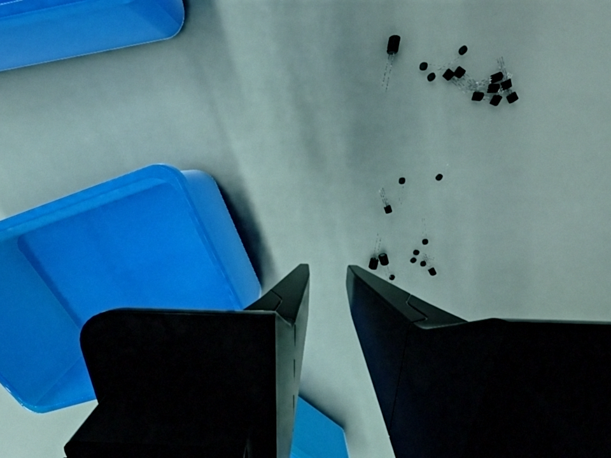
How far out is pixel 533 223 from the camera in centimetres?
18.8

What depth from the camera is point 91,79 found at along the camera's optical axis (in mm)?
145

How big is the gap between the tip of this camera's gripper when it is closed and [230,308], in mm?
120

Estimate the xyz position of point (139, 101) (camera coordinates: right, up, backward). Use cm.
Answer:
(-10.6, 8.1, -15.1)

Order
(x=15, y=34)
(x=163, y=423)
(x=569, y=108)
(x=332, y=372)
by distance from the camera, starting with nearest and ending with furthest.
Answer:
(x=163, y=423) < (x=15, y=34) < (x=569, y=108) < (x=332, y=372)

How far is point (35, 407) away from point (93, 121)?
0.194m

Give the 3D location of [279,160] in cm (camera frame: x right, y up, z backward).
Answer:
(-1.9, 4.7, -16.6)

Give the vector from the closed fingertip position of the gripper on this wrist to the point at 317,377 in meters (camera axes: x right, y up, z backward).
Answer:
(0.001, -0.118, -0.119)

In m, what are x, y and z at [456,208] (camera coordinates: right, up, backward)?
(0.108, 0.015, -0.182)

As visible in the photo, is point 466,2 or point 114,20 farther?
point 466,2

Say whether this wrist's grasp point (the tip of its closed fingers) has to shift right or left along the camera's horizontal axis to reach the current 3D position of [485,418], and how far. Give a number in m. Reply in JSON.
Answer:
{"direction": "right", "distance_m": 0.019}

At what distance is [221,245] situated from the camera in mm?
142

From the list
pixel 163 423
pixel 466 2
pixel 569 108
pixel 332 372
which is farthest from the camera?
pixel 332 372

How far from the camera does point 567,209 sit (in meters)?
0.186

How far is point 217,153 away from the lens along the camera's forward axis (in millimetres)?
163

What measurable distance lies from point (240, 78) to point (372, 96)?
83mm

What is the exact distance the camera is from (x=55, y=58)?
0.136m

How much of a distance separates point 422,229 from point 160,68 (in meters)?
0.206

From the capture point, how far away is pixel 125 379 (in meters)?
0.037

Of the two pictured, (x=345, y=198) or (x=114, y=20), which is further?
(x=345, y=198)

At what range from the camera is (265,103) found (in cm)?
15.4

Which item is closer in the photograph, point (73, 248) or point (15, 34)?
point (15, 34)

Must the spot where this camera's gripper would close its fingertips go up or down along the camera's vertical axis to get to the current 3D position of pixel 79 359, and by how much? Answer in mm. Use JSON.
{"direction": "down", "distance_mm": 84}

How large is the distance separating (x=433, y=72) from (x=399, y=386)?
17.3 cm

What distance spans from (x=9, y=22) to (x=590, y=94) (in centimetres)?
30.7

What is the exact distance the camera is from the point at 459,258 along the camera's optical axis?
19.5 centimetres

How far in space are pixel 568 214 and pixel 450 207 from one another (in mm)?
87
